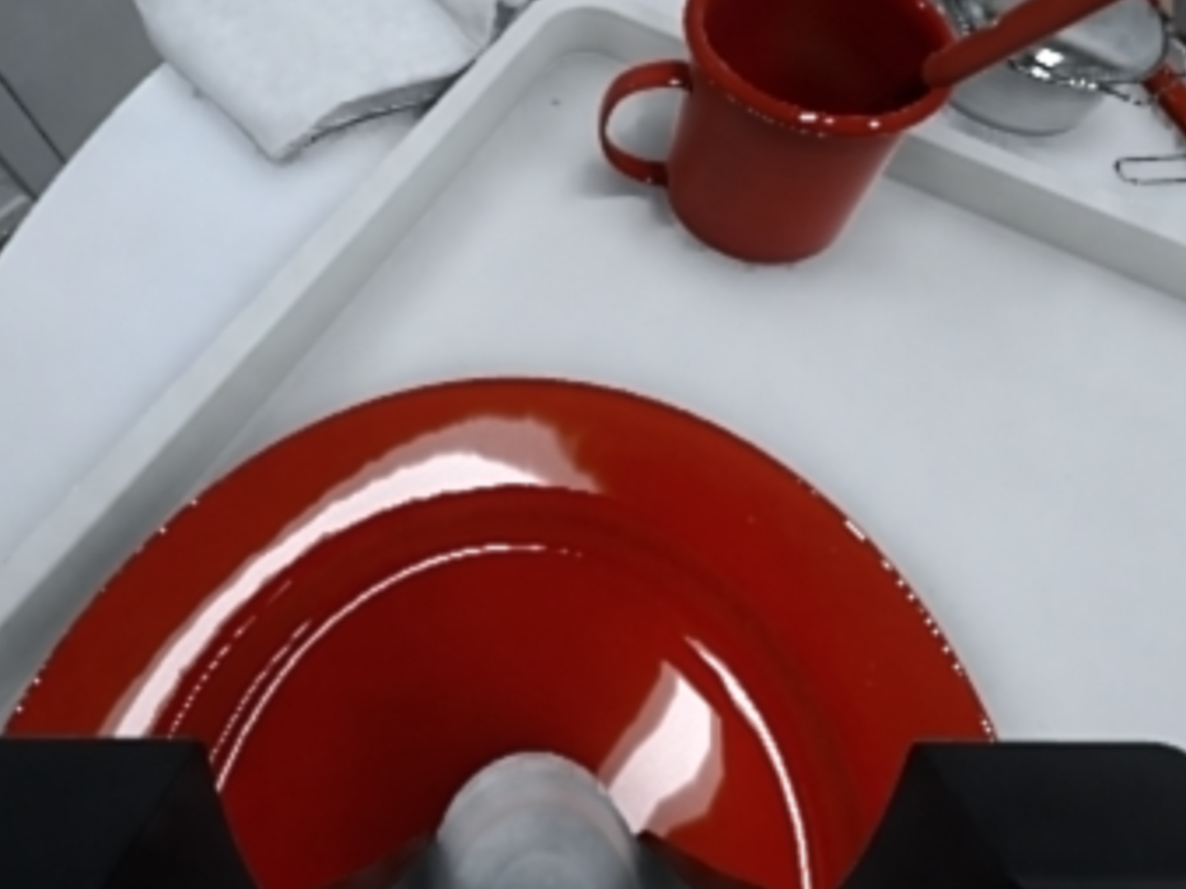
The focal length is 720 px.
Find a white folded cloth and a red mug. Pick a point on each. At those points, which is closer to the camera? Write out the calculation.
White folded cloth: at (292, 40), depth ~ 31.1 cm
Red mug: at (862, 26), depth ~ 26.8 cm
Depths: 26.8 < 31.1
Closer: red mug
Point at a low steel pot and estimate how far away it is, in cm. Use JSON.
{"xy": [1012, 92], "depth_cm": 32.2}
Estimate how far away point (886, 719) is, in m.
0.20
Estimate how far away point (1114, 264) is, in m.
0.29
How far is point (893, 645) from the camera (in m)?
0.20
